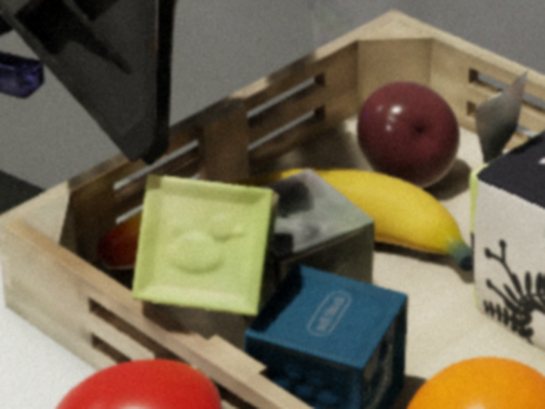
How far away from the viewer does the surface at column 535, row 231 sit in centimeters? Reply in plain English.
It's about 75.9 centimeters away.
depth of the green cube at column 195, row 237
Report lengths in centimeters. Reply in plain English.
The camera is 71.7 centimeters from the green cube at column 195, row 237.
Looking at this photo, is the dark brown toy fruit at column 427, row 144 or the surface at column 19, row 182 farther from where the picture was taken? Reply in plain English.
The surface at column 19, row 182 is the farther one.
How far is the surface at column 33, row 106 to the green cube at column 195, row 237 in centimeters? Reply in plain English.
It comes to 144.8 centimeters.
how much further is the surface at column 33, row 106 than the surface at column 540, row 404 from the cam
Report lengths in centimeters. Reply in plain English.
It's 146.8 centimeters deeper.
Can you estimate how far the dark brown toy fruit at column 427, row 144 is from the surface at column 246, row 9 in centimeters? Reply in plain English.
It's about 98.9 centimeters.
